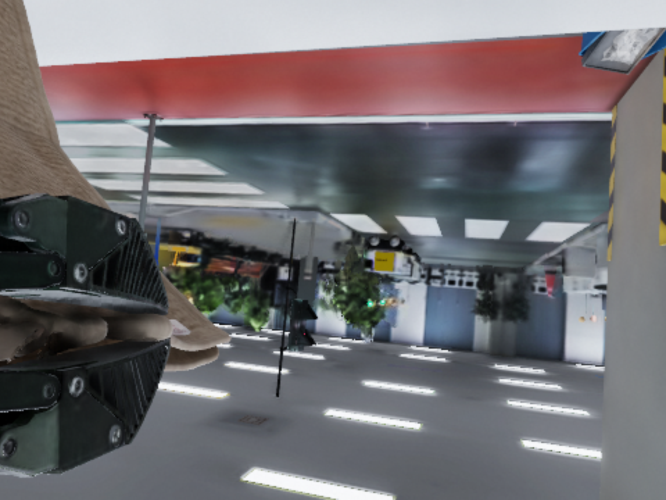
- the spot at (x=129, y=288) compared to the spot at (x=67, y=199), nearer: the spot at (x=67, y=199)
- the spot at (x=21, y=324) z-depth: 13.9 centimeters
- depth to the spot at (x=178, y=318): 27.3 centimeters
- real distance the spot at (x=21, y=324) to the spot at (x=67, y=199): 4.1 centimeters
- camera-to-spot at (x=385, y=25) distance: 48.6 centimeters
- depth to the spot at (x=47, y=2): 49.4 centimeters
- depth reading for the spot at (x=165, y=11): 49.4 centimeters
